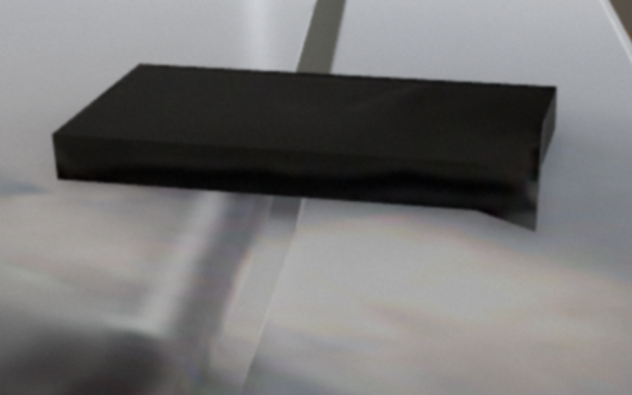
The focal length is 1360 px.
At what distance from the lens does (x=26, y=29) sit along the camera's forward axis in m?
0.402

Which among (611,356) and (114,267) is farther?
(114,267)

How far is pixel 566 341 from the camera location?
8.33 inches

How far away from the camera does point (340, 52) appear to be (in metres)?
0.372

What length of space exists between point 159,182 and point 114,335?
0.209 feet

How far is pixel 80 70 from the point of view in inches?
14.24

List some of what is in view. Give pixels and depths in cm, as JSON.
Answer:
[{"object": "flat block", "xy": [392, 146], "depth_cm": 26.8}]

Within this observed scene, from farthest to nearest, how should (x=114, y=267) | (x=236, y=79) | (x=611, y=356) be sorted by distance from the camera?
(x=236, y=79)
(x=114, y=267)
(x=611, y=356)

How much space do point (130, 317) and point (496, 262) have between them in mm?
65

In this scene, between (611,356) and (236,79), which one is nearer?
(611,356)

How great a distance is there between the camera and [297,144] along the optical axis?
271 millimetres

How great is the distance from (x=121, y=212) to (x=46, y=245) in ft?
0.063

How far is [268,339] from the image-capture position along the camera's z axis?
0.709ft

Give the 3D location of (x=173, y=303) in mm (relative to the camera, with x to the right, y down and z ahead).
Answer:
(-24, 18, 230)

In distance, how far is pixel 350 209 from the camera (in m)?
0.266

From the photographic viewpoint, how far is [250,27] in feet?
1.307

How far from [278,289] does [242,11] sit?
0.198 meters

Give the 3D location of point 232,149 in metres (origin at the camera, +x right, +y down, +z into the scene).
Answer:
(-0.016, -0.009, 0.271)
